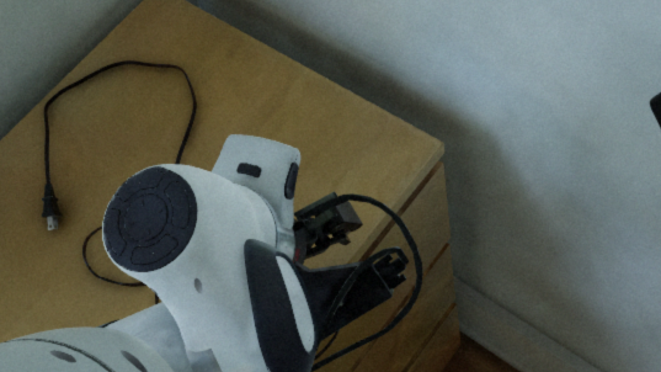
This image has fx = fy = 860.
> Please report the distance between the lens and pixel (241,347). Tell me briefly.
Approximately 55.4 cm.
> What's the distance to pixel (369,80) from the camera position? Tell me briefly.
115.9 cm, roughly.
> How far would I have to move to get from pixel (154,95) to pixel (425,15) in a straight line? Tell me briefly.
Close to 36.9 cm.
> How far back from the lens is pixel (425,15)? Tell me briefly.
Depth: 94.1 cm.
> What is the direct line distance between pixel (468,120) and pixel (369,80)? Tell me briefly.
approx 16.5 cm
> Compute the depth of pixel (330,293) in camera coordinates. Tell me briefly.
It's roughly 68.8 cm from the lens.
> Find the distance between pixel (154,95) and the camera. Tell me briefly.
Approximately 109.5 cm.
